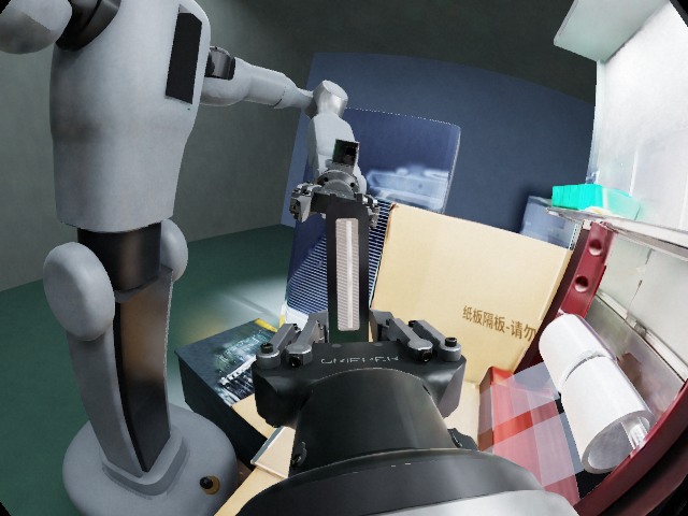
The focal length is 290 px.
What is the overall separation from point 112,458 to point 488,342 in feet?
3.081

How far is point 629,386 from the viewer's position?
182 millimetres

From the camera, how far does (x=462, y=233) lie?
1.577 feet

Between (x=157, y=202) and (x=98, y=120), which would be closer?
(x=98, y=120)

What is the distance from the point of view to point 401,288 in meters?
0.544

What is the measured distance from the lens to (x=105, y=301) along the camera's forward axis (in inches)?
11.35

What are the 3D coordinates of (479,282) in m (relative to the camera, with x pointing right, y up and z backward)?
(0.251, -0.045, -0.495)

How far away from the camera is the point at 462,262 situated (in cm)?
49.6

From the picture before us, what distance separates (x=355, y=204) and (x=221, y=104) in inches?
20.72

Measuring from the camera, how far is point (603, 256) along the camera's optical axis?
0.371 metres

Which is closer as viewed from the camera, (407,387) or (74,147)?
(407,387)

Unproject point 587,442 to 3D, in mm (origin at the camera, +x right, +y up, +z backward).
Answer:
(242, -184, -174)

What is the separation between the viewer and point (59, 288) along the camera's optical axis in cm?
25.7

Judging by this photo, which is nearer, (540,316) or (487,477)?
(487,477)

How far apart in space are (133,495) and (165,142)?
859 millimetres

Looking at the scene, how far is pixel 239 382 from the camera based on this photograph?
93.3 centimetres

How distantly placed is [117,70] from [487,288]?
2.153 ft
